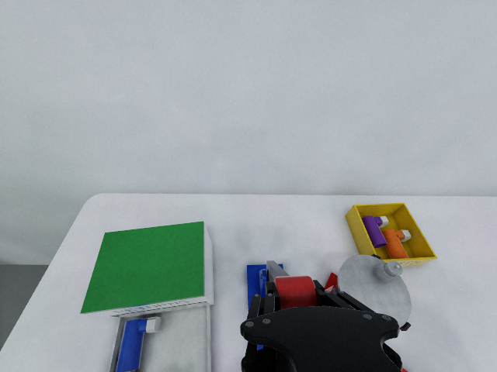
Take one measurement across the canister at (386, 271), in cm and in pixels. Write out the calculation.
Actual span: about 4.0 cm
Endpoints: (376, 276), (400, 265)
Apparent span = sqrt((400 - 376)^2 + (276 - 265)^2) = 26 px
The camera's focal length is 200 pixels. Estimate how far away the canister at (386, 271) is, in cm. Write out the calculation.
Depth = focal length * actual span / apparent span = 200 * 4.0 / 26 = 30.8 cm
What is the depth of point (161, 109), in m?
0.347
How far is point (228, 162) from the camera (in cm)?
45.3
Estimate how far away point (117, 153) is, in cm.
43.1
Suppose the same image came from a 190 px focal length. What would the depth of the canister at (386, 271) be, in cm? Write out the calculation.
Depth = focal length * actual span / apparent span = 190 * 4.0 / 26 = 29.2 cm
